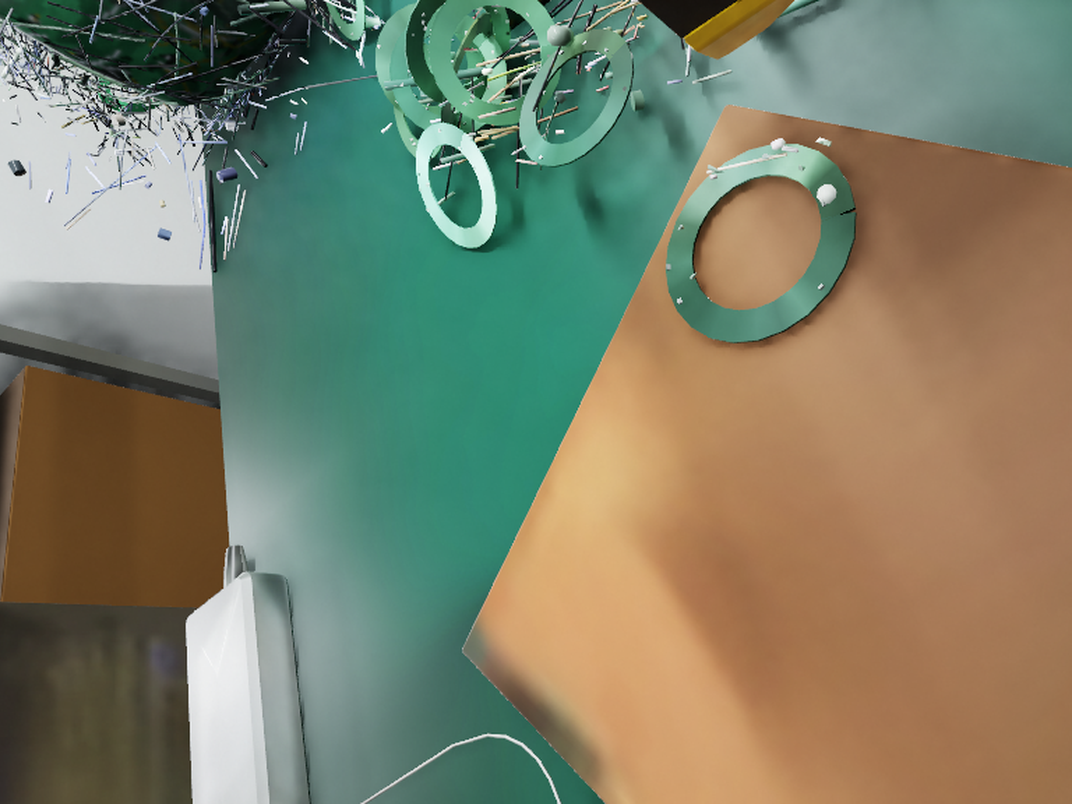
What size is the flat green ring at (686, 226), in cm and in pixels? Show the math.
Actual span ≈ 6.7 cm
Edges: (706, 336), (815, 150)
Apparent span = √((815 - 706)² + (336 - 150)²) = 216 px
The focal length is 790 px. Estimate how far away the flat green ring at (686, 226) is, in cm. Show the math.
Distance from the camera = focal length · actual span / apparent span = 790 · 6.7 / 216 = 24.5 cm
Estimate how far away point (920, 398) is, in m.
0.212
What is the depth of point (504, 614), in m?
0.282
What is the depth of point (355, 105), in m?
0.569
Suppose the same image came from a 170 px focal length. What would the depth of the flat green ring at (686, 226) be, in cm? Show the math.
Distance from the camera = focal length · actual span / apparent span = 170 · 6.7 / 216 = 5.3 cm
